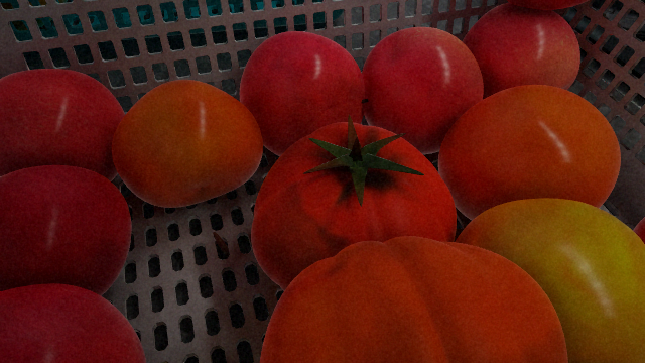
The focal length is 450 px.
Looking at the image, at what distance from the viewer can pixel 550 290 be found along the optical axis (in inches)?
4.66

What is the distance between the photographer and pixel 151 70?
22.0 centimetres

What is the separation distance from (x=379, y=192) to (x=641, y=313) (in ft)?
0.25

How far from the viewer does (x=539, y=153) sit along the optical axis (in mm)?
161

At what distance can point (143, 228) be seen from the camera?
0.20m

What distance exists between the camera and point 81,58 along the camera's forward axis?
295 millimetres

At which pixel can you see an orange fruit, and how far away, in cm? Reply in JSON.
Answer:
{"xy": [224, 138], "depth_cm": 17.8}

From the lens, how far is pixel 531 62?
212 millimetres

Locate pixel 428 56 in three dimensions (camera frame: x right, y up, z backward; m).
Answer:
(0.046, 0.054, -0.197)

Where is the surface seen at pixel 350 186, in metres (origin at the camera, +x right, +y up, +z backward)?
(0.009, -0.001, -0.147)

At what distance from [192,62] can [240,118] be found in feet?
0.19

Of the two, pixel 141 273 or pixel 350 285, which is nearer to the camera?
pixel 350 285

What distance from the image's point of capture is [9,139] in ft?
0.54

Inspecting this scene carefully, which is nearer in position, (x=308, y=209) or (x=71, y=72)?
(x=308, y=209)

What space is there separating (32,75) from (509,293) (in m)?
0.18

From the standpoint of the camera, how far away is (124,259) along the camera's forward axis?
169 millimetres

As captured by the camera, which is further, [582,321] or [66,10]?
[66,10]

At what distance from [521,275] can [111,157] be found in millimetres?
165
